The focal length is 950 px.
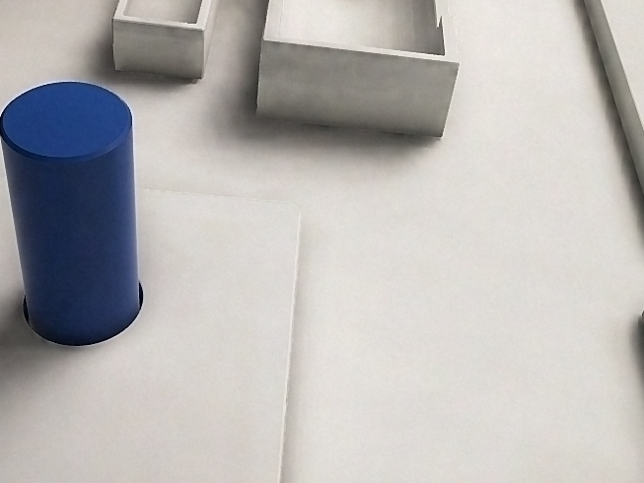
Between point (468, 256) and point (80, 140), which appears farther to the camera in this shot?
point (468, 256)

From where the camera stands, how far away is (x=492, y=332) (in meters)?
0.169

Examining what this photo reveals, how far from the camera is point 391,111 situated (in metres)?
0.200

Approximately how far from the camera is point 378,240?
7.14 inches

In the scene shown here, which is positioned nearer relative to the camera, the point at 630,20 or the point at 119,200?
the point at 119,200

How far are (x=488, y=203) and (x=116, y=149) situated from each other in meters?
0.092

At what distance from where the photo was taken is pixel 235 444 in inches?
5.28

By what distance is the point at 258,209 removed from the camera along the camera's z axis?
0.165 metres

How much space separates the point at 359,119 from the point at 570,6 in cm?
8.4

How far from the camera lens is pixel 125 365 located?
14.1cm

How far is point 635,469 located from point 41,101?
0.347ft

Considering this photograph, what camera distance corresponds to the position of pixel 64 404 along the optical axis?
13.6 centimetres

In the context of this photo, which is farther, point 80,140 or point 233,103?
point 233,103

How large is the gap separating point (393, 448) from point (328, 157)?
0.068 m

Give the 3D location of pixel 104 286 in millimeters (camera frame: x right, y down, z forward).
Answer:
(-30, 6, 136)

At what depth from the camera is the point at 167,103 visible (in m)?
0.203

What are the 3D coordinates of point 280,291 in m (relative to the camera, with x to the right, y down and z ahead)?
(-0.006, 0.008, 0.153)
